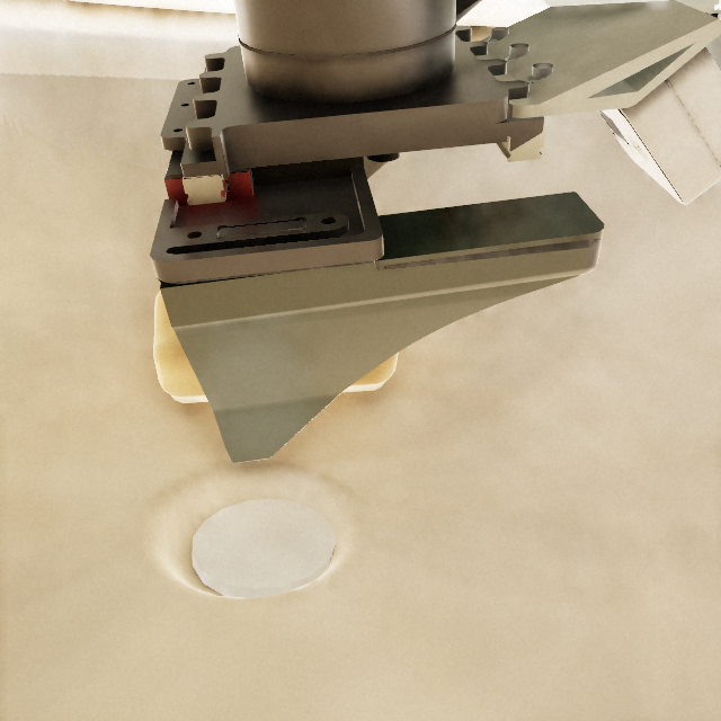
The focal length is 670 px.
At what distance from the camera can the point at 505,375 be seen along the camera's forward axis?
25.0 cm

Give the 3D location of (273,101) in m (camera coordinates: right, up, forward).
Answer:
(-0.022, 0.064, 0.165)

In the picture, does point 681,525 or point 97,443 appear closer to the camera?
point 681,525

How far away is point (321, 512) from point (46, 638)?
0.278 feet

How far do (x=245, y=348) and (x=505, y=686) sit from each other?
0.09 metres

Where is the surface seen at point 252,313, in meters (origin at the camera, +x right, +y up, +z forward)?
(-0.024, 0.010, 0.150)

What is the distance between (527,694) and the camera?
13.3 cm

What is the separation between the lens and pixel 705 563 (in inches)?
6.12

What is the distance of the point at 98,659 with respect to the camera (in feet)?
0.47

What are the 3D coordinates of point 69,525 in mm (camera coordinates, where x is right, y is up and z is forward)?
(-80, -45, 184)

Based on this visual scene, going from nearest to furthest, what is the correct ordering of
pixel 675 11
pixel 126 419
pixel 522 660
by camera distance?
pixel 522 660
pixel 675 11
pixel 126 419

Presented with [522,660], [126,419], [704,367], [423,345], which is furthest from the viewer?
[423,345]

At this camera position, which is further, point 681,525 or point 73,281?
point 73,281

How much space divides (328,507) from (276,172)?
0.10m

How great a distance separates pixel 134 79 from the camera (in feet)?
1.00

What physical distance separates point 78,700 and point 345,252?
10.5 cm

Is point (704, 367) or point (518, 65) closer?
point (518, 65)

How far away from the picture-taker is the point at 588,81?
6.21 inches

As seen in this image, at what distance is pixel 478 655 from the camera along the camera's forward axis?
0.14 meters

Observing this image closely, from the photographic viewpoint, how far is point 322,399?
192mm

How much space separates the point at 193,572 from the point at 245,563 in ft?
0.05

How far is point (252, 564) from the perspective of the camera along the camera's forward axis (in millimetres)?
185

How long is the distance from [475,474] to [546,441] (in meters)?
0.03
